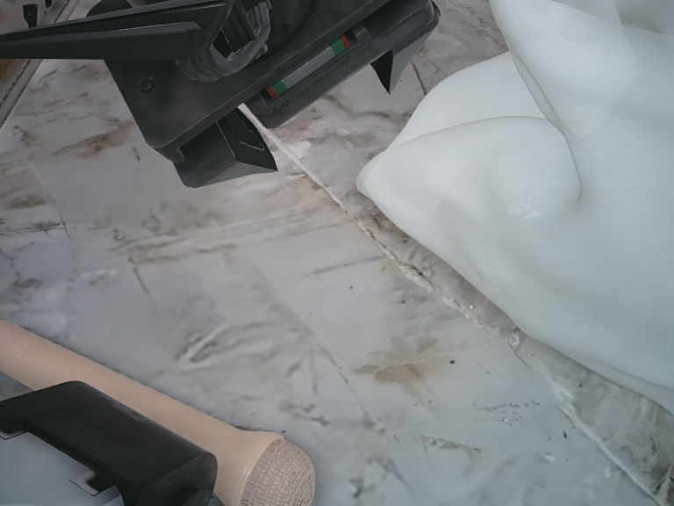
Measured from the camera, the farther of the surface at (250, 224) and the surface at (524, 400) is the surface at (250, 224).
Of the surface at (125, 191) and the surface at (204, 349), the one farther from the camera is the surface at (125, 191).
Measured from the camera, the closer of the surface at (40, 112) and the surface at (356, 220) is the surface at (356, 220).
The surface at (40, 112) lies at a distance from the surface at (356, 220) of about 0.29 m.
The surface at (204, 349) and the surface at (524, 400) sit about 0.21 m from each other.
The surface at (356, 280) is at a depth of 0.48 m.
